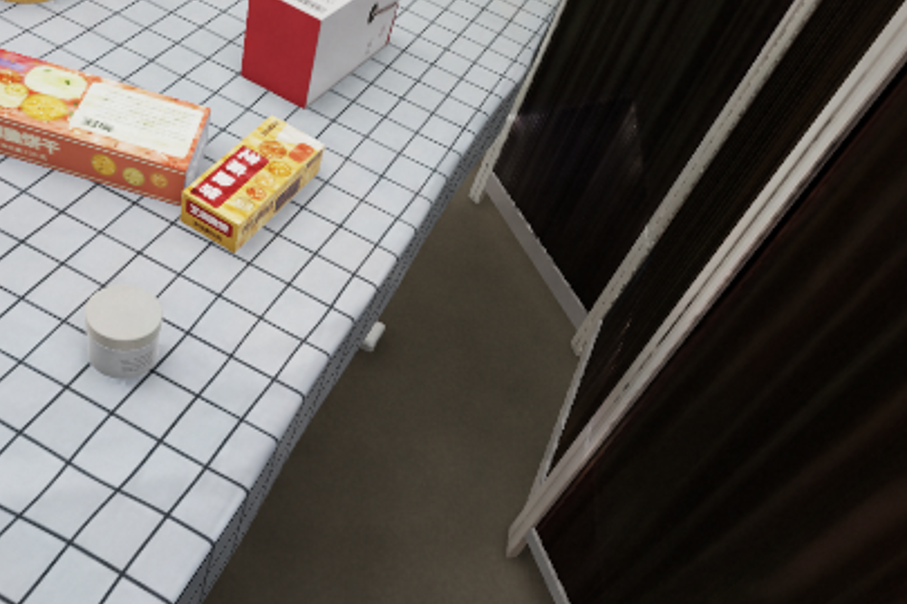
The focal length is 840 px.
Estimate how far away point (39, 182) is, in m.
0.72
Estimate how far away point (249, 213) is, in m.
0.71
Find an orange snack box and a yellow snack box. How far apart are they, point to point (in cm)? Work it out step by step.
Orange snack box: pixel (77, 144), depth ≈ 70.7 cm
Yellow snack box: pixel (263, 153), depth ≈ 76.2 cm
Gap in the image plane ≈ 14.9 cm
Depth gap = 76.2 - 70.7 = 5.5 cm
Straight-line distance = sqrt(gap in the image plane^2 + depth gap^2) = sqrt(14.9^2 + 5.5^2) = 15.9 cm
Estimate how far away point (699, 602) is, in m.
1.05
